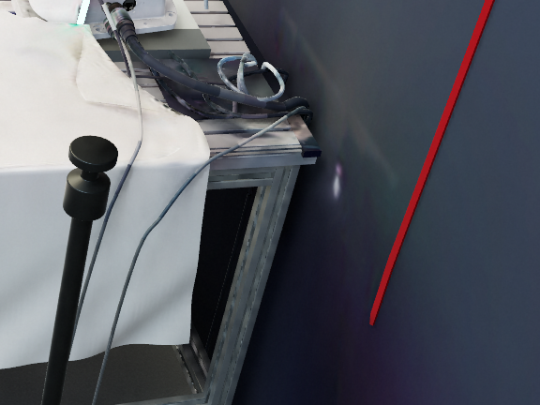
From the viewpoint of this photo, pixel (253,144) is 1.9 meters away.
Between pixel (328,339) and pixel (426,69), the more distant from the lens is pixel (328,339).
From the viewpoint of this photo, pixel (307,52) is 2.0 meters away.
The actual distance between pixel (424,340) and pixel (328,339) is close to 0.3 meters.
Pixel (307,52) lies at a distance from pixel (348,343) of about 0.4 meters.
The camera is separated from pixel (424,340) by 1.8 meters.
